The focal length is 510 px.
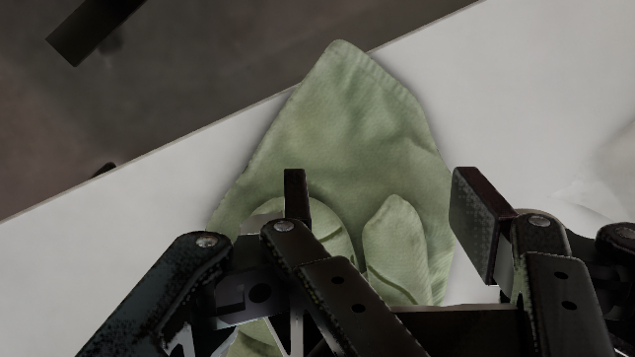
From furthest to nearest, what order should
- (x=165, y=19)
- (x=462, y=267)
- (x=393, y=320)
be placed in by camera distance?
1. (x=165, y=19)
2. (x=462, y=267)
3. (x=393, y=320)

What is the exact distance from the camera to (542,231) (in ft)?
0.408

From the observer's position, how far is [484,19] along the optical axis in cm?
44.6

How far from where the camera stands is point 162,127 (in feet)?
3.750

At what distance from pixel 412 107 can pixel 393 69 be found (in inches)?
1.42

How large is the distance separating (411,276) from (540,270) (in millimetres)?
336

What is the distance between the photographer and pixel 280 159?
1.431 ft

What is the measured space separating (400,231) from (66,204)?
0.915 ft

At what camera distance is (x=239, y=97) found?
115.5 centimetres

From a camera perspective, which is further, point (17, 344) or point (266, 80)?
point (266, 80)

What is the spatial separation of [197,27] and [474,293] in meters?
0.853

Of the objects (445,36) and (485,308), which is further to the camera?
(445,36)

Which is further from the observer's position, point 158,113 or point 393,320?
point 158,113

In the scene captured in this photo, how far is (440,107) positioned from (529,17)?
0.356 feet

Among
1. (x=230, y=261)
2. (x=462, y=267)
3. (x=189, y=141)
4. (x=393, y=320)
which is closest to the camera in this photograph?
(x=393, y=320)

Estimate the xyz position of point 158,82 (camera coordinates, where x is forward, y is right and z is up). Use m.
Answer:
(1.120, -0.352, 0.212)

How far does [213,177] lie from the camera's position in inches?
17.24

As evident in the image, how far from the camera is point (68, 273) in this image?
0.436 metres

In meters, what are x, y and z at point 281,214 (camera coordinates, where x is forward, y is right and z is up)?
(0.141, -0.010, -0.010)

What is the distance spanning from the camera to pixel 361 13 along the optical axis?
1.158 m

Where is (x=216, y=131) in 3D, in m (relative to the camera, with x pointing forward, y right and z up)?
(0.430, -0.085, 0.040)

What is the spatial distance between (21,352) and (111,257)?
0.119 m

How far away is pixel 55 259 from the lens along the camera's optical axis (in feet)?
1.416
